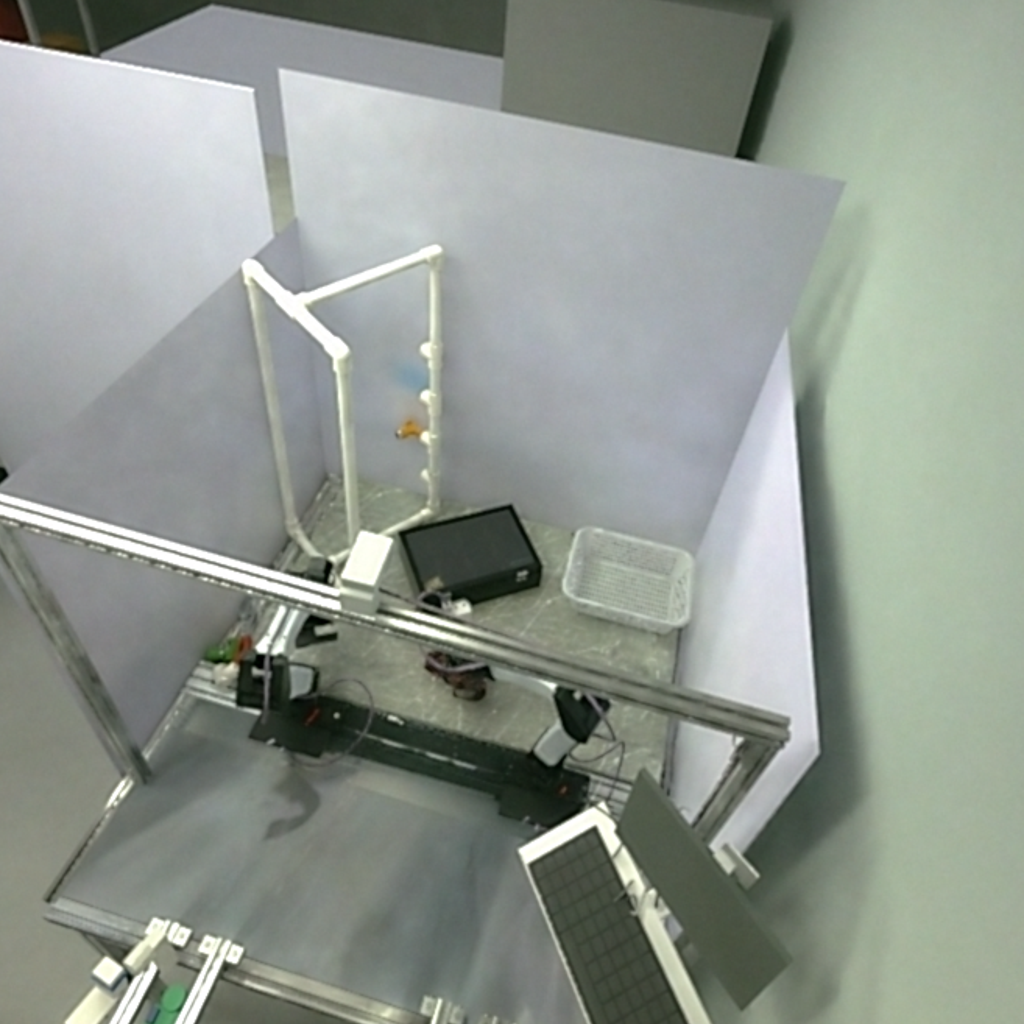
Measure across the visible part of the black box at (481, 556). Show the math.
Physical size ≈ 36.3 cm
Edges: (406, 575), (532, 544)
Apparent size = √((532 - 406)² + (575 - 544)²) = 130 px
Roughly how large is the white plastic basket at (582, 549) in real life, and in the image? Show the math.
Physical size ≈ 35.2 cm
Edges: (567, 564), (691, 595)
Apparent size = √((691 - 567)² + (595 - 564)²) = 128 px
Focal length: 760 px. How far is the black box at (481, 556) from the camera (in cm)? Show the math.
Depth = focal length · physical size / apparent size = 760 · 36.3 / 130 = 212.2 cm
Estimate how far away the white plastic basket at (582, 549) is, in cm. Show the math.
Depth = focal length · physical size / apparent size = 760 · 35.2 / 128 = 209.0 cm
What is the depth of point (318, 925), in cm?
153.2
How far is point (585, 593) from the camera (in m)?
2.185
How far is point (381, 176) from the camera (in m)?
1.733
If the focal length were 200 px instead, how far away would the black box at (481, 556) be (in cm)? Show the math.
Depth = focal length · physical size / apparent size = 200 · 36.3 / 130 = 55.8 cm
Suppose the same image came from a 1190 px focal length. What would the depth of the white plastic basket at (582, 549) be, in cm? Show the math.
Depth = focal length · physical size / apparent size = 1190 · 35.2 / 128 = 327.2 cm
